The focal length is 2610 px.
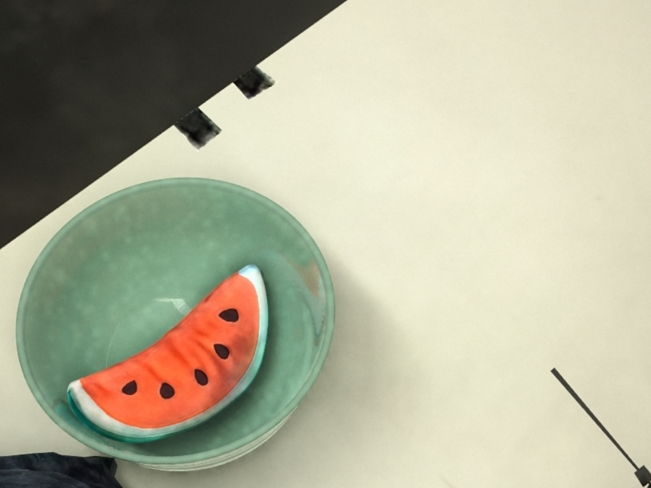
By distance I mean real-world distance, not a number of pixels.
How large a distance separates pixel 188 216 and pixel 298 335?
88mm

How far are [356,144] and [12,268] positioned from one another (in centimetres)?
20.9

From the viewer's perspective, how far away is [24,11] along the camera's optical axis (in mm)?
2507

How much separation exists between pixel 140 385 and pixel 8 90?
1.138 metres

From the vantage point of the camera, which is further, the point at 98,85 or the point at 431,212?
the point at 98,85

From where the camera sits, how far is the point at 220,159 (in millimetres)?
1504

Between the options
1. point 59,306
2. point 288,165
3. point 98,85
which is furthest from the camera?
point 98,85

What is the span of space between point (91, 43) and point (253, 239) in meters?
1.108

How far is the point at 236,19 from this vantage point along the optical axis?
2.481 m

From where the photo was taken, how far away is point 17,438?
1.429m

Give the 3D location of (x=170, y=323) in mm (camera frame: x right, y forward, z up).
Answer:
(-85, 1440, -44)

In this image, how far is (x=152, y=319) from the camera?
4.723 feet

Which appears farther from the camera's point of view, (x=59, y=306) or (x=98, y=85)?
(x=98, y=85)

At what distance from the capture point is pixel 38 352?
53.94 inches

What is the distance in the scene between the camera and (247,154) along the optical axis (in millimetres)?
1504

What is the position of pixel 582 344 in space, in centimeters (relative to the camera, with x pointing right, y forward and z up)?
(14.1, 142.6, -5.5)

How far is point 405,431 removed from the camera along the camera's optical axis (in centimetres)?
141.0
